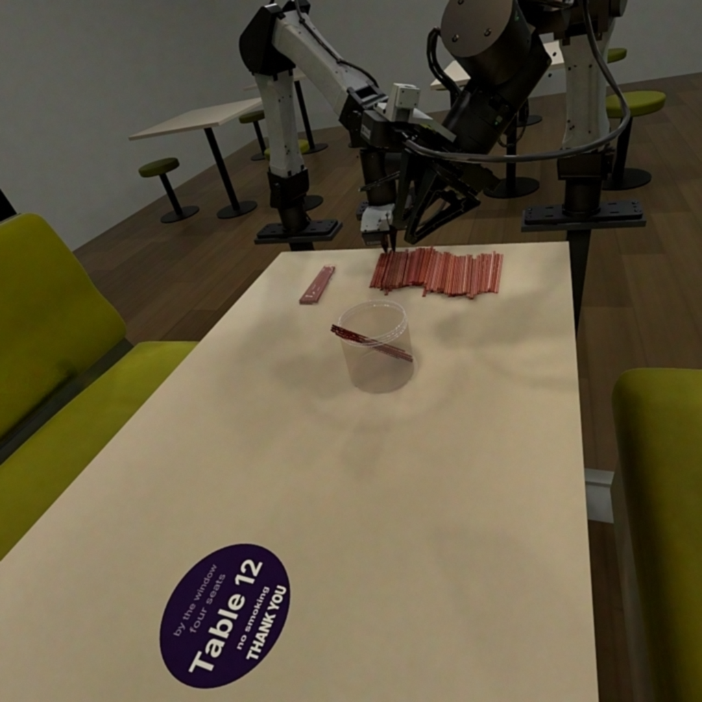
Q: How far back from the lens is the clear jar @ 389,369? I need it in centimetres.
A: That's 56.4 cm.
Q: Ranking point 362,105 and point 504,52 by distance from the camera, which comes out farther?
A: That's point 362,105.
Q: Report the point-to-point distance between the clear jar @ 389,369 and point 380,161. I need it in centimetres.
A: About 41.4 cm, straight-line.
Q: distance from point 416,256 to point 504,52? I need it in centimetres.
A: 50.8 cm or so.
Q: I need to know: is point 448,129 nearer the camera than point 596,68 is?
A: yep
